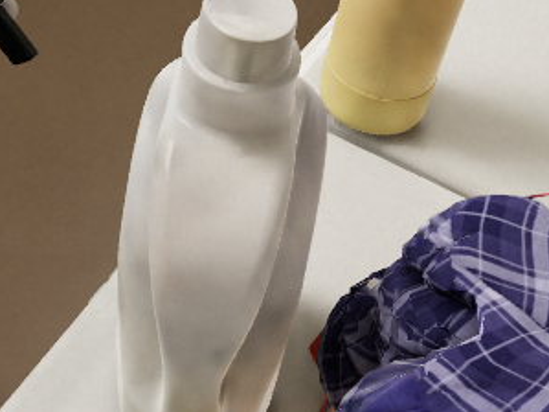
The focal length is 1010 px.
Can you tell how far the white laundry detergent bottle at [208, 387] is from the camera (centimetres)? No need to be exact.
51 centimetres.
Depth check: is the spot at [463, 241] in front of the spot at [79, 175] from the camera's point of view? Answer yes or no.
Yes.
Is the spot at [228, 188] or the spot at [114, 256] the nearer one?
The spot at [228, 188].
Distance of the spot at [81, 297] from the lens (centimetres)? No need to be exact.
204 centimetres.
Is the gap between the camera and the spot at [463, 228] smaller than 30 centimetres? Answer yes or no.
No.
